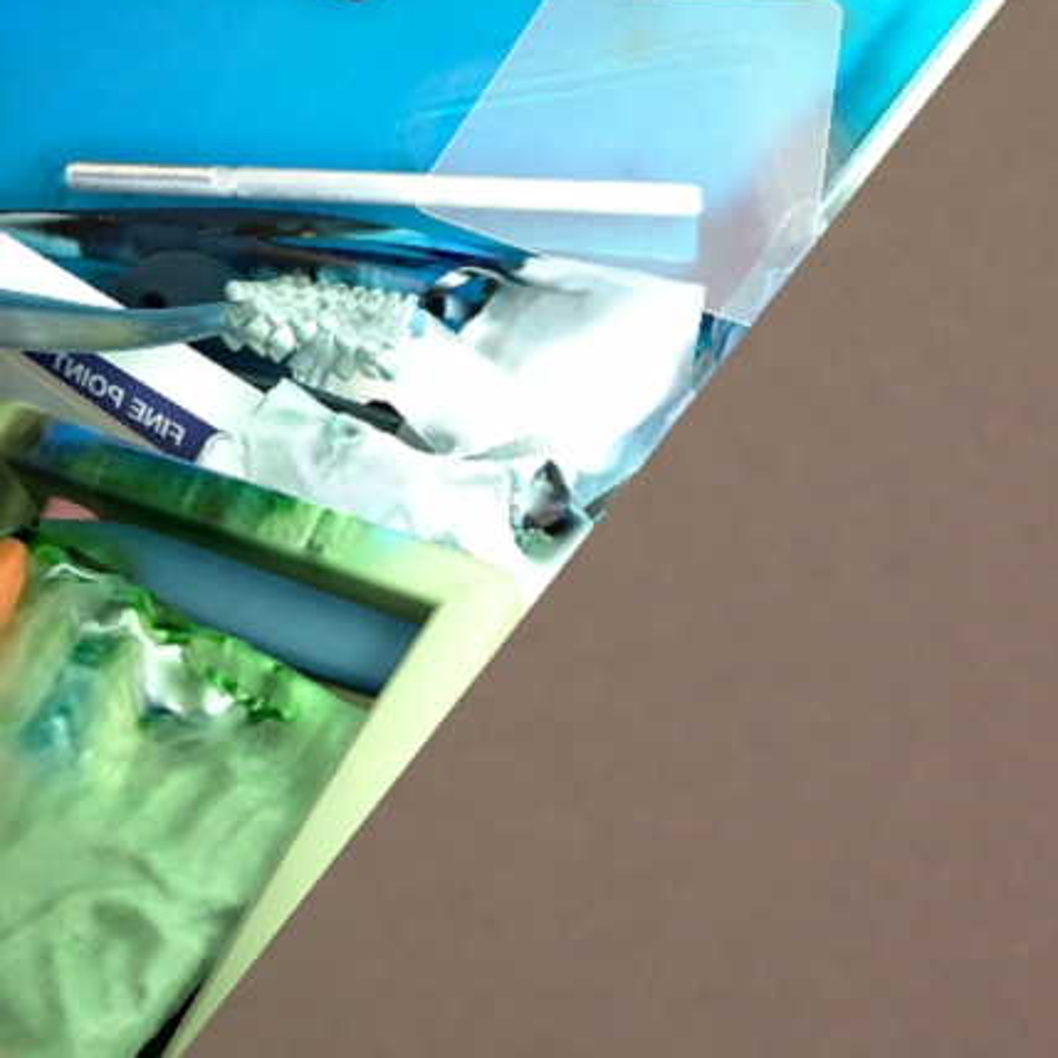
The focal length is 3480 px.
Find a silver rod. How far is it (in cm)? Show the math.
Pixel: (305, 189)
Endpoints: (67, 175), (417, 189)
Apparent size = √((417 − 67)² + (189 − 175)²) = 350 px
Physical size ≈ 6.3 cm
Distance from the camera = focal length × physical size / apparent size = 3480 × 6.3 / 350 = 62.6 cm
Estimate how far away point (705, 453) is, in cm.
28.6
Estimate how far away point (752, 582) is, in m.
0.281
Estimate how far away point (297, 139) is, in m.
0.638
